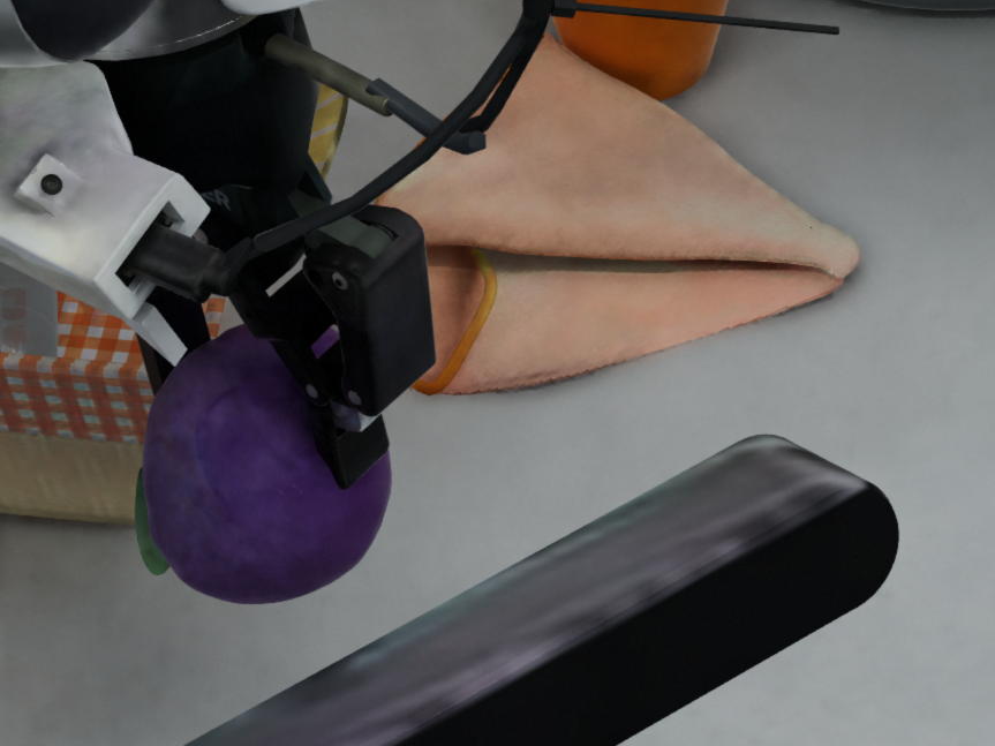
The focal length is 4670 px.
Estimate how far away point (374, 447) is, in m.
1.36
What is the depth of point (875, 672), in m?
1.49
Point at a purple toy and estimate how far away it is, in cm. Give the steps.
Position in the image: (253, 474)
Edges: (151, 404), (341, 576)
Size in pixels = sqrt((341 - 151)**2 + (576 - 404)**2) = 256 px
Actual size ~ 7.5 cm
Depth = focal length * actual size / size in pixels = 4670 * 7.5 / 256 = 136.8 cm
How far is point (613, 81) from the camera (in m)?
1.66
